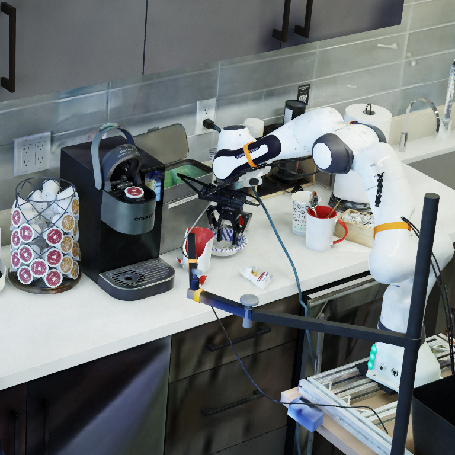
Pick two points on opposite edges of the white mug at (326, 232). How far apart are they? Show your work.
Actual size ≈ 13.1 cm
Opposite edges: (326, 206), (326, 249)
Size in pixels = 249 - 206 = 43 px
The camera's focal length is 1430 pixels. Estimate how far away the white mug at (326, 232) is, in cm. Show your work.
Distance = focal length · actual size / size in pixels = 1430 · 13.1 / 43 = 435.7 cm
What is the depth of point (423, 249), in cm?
314.0
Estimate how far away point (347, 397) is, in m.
3.66
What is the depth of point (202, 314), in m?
3.88
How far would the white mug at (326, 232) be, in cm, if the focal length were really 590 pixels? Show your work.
Distance = focal length · actual size / size in pixels = 590 · 13.1 / 43 = 179.7 cm
